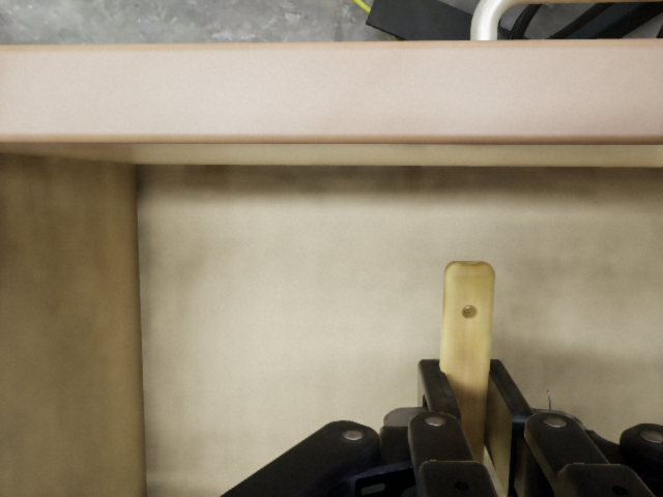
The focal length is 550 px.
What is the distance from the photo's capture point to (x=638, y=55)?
0.094 metres

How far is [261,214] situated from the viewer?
227mm

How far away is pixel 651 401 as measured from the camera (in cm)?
22.5

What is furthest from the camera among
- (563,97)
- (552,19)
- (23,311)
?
(552,19)

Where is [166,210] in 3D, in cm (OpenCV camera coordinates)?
(-6.9, -1.6, 22.9)

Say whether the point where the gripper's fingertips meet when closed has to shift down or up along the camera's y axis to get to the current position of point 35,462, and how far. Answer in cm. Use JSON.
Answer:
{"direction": "down", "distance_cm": 2.0}

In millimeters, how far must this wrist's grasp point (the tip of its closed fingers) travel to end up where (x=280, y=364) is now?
90

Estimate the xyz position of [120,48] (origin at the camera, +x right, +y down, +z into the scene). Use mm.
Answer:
(-38, -36, 100)

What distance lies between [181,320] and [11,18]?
3.156 ft

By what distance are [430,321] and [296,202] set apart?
74mm

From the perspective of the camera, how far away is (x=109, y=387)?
0.681ft

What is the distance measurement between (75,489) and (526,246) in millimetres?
187

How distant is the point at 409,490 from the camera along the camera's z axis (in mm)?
116

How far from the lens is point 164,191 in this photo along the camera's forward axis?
228mm

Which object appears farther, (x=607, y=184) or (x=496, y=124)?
(x=607, y=184)

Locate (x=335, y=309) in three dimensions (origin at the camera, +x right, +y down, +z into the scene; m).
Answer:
(0.002, 0.025, 0.229)

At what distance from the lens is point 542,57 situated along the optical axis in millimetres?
95

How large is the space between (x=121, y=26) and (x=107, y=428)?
89.6 cm

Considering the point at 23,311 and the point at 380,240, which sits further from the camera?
the point at 380,240

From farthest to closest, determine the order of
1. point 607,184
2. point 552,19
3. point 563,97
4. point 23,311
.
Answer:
point 552,19
point 607,184
point 23,311
point 563,97

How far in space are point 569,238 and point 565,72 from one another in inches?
5.45

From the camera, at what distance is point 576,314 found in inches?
8.76

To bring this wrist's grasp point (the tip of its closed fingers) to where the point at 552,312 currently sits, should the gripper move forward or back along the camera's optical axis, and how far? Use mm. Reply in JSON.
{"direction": "forward", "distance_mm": 57}

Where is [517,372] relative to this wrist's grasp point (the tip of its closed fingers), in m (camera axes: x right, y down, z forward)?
(0.039, 0.008, 0.061)

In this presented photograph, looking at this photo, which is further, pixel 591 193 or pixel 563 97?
pixel 591 193

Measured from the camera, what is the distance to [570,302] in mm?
222

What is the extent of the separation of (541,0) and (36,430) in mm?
196
